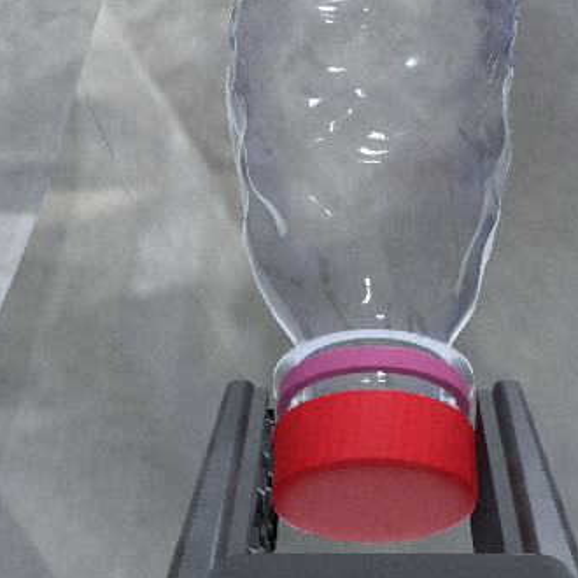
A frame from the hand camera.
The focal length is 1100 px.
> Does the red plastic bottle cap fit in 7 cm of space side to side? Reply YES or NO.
YES
